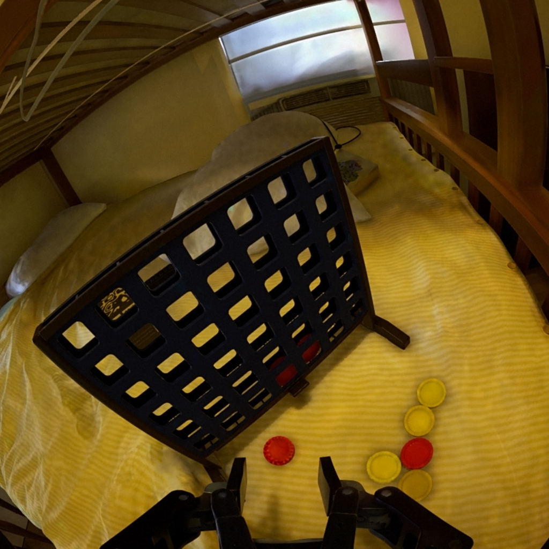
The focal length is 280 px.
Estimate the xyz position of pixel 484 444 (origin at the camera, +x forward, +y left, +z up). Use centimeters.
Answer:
(17.0, -19.2, -15.5)

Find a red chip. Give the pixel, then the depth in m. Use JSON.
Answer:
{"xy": [280, 454], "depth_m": 0.239}

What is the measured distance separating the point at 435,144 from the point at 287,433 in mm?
718

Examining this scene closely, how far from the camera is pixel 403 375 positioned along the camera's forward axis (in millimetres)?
272

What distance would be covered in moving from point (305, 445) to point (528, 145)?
1.457 feet

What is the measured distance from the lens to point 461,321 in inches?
10.88

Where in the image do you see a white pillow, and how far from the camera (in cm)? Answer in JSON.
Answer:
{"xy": [54, 240], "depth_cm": 118.2}

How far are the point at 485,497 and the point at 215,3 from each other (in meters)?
1.271

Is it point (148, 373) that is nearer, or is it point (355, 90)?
point (148, 373)

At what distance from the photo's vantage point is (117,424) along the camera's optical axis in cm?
30.4

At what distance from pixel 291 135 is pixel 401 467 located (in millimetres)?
667

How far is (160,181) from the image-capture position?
1565 millimetres

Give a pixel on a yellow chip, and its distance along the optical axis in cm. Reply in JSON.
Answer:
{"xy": [417, 419], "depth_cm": 22.3}

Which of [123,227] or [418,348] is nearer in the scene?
[418,348]

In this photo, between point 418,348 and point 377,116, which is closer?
point 418,348

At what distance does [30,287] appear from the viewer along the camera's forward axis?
3.169 feet

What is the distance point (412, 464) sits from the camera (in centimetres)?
19.1

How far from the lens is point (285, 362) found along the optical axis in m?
0.252

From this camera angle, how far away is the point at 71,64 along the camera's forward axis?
515mm

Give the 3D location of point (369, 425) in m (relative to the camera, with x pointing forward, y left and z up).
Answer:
(0.242, -0.095, -0.153)
